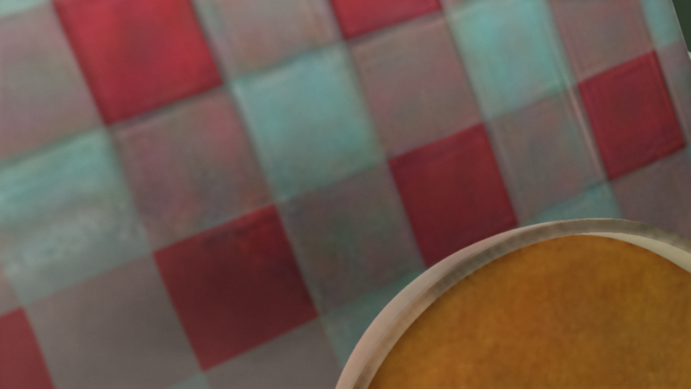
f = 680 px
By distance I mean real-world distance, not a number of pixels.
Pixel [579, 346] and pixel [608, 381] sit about 11mm from each other.
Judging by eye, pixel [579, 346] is 150mm from the camera.
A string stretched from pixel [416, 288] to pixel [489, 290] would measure 18mm.
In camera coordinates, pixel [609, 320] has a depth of 152mm.
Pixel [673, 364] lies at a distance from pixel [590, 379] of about 22mm.
